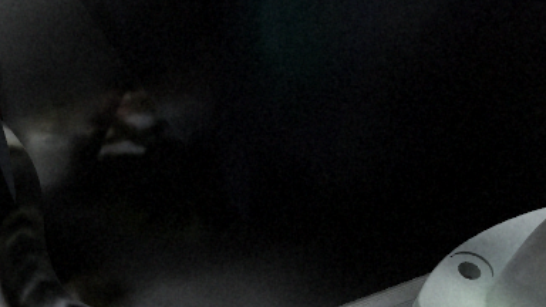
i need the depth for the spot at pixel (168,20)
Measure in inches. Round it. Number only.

11

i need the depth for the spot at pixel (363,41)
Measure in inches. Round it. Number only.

8

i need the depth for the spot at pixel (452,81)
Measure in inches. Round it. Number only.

10

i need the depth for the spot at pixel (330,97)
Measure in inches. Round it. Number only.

9

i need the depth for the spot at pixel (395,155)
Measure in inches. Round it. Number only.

11

